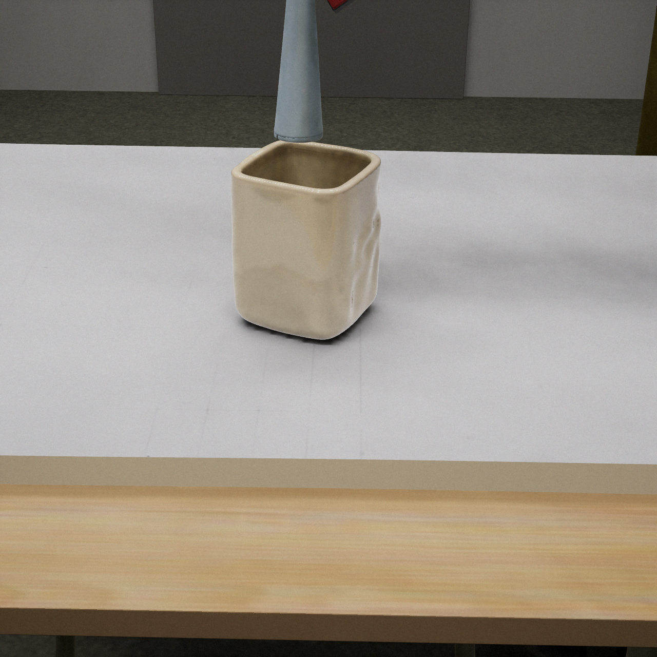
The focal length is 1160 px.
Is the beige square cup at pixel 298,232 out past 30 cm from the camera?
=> yes
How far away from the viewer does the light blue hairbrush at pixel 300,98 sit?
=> 70.0 cm
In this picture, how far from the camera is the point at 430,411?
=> 68.4 cm
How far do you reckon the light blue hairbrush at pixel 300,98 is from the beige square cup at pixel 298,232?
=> 8.1 cm
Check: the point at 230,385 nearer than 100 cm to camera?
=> yes
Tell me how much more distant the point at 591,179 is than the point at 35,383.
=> 30.6 cm
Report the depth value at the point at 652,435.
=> 66.3 cm
